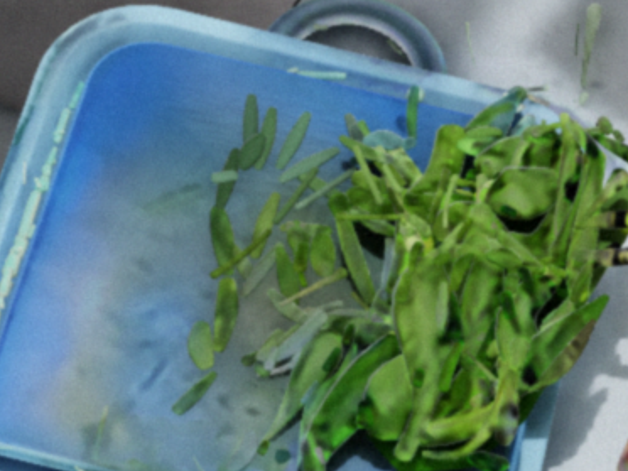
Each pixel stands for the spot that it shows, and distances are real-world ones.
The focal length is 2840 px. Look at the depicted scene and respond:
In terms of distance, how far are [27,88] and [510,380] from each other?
3.512 ft

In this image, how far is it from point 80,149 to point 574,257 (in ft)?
0.58

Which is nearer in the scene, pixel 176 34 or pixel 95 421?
pixel 95 421

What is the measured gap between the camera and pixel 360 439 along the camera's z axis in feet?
3.00

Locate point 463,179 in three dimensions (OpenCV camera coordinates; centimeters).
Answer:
(4.9, -1.8, 94.2)

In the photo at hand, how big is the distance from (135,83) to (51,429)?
13.6 centimetres

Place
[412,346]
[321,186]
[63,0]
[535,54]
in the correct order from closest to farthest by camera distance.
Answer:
[412,346]
[321,186]
[535,54]
[63,0]

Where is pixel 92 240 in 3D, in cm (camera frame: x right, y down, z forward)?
(-7.4, 0.2, 94.7)

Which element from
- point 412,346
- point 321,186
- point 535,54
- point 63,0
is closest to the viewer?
point 412,346

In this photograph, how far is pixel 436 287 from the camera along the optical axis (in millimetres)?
912

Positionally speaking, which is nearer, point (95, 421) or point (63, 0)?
point (95, 421)

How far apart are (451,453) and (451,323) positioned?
0.04 meters

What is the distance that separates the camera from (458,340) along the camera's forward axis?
905 millimetres

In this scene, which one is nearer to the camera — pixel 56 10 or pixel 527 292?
pixel 527 292

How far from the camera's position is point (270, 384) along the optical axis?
0.92 m

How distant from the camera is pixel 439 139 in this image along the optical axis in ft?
3.14

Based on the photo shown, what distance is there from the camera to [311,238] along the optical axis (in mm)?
952

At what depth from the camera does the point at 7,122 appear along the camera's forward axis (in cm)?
195.0

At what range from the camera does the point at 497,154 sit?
0.95m

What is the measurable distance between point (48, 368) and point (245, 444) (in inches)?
2.73

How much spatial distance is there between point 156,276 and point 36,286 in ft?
0.13

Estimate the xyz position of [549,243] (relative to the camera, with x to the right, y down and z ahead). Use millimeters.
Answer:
(76, 3, 924)

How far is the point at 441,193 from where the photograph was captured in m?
0.93
